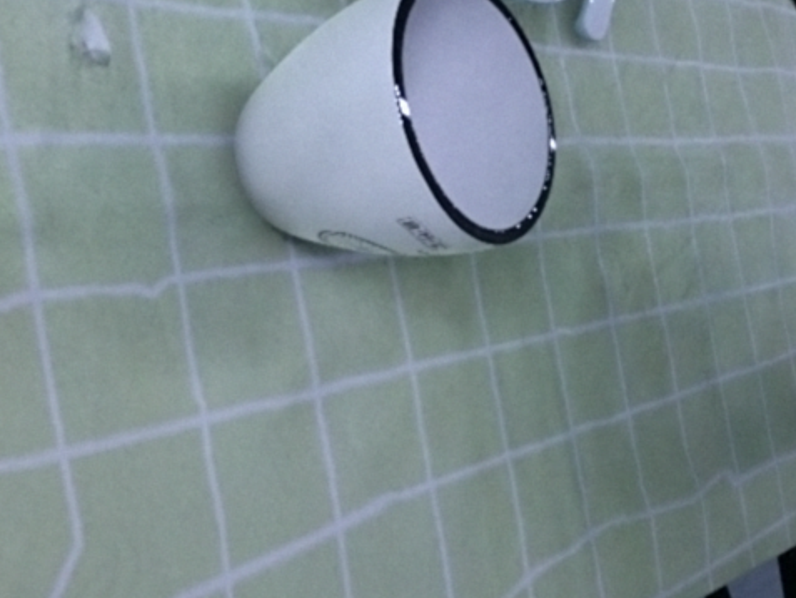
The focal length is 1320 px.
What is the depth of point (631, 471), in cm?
54.8
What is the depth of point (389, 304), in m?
0.435
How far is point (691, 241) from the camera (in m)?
0.632
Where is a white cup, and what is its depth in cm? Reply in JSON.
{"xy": [424, 172], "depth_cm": 33.3}
